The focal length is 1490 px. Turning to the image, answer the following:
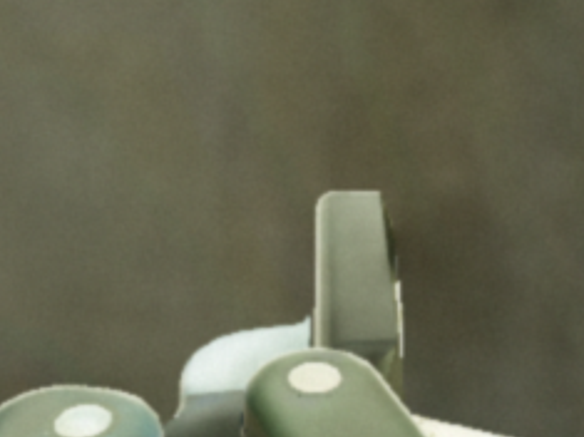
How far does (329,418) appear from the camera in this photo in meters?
0.117

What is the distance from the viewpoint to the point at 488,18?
35.5 centimetres

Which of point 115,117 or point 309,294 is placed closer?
point 115,117

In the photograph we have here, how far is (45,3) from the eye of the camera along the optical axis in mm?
304

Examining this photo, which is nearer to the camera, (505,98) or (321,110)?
(321,110)

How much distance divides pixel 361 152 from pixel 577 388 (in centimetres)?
8.6

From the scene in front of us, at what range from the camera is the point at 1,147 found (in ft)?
0.985

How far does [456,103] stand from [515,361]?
65 millimetres

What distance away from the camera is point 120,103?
0.312m

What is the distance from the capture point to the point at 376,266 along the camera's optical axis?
14.4cm

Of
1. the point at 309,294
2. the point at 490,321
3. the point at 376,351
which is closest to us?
the point at 376,351

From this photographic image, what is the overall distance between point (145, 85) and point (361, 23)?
0.180 feet

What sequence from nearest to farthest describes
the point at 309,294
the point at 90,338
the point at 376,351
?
the point at 376,351
the point at 90,338
the point at 309,294

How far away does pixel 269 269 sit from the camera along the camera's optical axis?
329mm

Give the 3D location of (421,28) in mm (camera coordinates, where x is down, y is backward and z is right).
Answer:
(-44, -346, 30)

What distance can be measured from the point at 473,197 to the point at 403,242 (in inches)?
0.88

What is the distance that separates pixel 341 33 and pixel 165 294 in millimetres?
72

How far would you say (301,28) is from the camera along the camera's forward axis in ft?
1.088

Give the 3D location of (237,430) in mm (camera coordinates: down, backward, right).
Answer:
(18, -125, -5)

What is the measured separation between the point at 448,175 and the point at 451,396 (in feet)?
0.173

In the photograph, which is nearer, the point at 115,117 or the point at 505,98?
the point at 115,117

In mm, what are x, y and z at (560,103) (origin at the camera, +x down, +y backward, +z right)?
(-29, -366, 66)

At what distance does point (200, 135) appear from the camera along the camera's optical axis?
32.0cm
